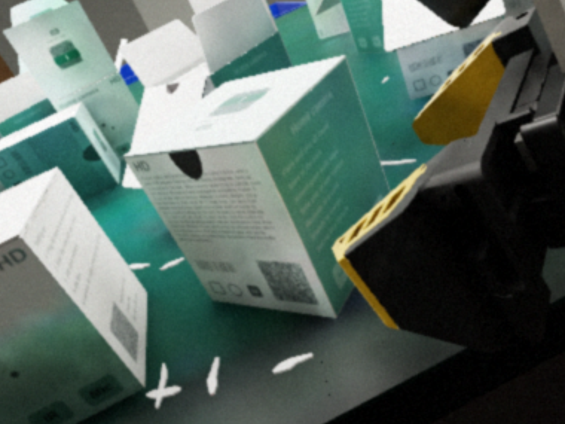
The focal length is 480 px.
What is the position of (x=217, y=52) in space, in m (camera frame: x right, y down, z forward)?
(-0.046, -0.115, 0.347)

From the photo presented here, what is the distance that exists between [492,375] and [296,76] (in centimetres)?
16.6

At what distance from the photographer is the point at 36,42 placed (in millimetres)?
551

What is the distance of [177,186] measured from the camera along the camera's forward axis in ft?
0.760

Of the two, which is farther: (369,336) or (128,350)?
(128,350)

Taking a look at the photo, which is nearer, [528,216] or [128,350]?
[528,216]

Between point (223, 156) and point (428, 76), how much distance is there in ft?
0.892

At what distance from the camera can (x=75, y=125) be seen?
0.515m

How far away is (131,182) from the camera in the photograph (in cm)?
38.1

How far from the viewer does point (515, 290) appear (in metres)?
0.133

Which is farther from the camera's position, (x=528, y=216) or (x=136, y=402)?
(x=136, y=402)

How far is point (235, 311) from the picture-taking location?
0.269 m

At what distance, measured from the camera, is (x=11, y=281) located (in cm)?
20.9

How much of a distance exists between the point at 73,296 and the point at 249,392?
8.9 centimetres

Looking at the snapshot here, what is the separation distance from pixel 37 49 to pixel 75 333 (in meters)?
0.445

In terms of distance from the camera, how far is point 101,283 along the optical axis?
25.9 centimetres

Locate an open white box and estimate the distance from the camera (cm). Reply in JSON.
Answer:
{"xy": [40, 23], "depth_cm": 54.5}

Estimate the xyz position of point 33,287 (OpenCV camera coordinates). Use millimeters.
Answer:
(-106, 32, 212)
